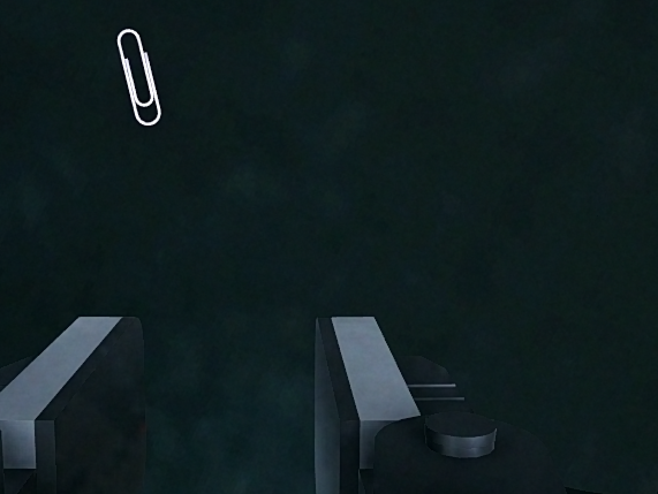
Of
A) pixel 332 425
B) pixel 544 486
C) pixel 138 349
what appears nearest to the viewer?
pixel 544 486

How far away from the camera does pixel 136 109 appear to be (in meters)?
0.253

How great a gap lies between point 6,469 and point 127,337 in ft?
0.094

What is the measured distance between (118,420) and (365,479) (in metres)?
0.035

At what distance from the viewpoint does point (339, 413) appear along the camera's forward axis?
0.235 ft

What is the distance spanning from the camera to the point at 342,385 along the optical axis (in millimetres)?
79

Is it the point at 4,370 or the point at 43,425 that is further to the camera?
the point at 4,370

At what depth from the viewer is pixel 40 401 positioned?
0.074 m

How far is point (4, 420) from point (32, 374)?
12 mm

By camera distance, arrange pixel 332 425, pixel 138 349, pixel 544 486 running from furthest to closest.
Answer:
pixel 138 349, pixel 332 425, pixel 544 486

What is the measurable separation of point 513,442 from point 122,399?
4.7 centimetres

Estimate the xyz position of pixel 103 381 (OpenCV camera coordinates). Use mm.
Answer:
(-22, 13, 86)

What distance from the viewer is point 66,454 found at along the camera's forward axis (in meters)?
0.073

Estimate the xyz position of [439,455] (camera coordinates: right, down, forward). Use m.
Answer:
(0.008, 0.014, 0.061)

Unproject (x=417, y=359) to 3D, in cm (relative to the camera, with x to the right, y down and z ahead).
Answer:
(1.0, 1.3, 10.0)

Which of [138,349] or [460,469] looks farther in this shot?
[138,349]

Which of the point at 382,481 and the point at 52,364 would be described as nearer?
the point at 382,481

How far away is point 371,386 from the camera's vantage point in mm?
79

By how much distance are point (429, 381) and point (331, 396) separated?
0.016 meters

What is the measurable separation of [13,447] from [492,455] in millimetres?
37

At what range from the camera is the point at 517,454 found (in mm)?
62

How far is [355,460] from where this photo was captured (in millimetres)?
71

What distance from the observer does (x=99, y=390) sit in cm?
8.4
